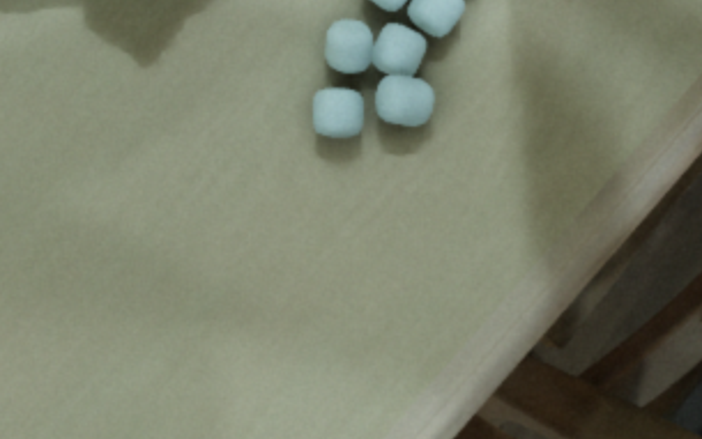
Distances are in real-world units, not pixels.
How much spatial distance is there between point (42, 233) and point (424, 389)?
0.197 m

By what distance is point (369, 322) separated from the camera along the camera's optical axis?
2.825 ft

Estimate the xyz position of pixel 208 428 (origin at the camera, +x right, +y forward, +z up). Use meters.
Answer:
(-0.068, 0.853, -0.099)

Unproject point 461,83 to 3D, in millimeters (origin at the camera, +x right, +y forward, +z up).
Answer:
(53, 870, 66)

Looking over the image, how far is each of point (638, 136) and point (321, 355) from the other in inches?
7.34

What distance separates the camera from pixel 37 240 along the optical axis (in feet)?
2.786

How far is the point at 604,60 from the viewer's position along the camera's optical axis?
34.48 inches

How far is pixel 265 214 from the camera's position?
85.9 cm

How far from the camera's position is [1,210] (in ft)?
2.783

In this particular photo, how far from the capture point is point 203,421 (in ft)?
2.797

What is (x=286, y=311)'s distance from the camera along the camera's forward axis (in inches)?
33.78

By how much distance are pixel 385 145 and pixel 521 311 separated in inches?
4.03

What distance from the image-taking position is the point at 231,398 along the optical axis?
2.802 ft

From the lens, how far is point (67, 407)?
2.780ft

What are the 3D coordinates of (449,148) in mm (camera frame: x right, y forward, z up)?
(48, 868, 34)

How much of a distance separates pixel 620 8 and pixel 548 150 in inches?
3.08

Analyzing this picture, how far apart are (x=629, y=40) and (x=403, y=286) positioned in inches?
6.40
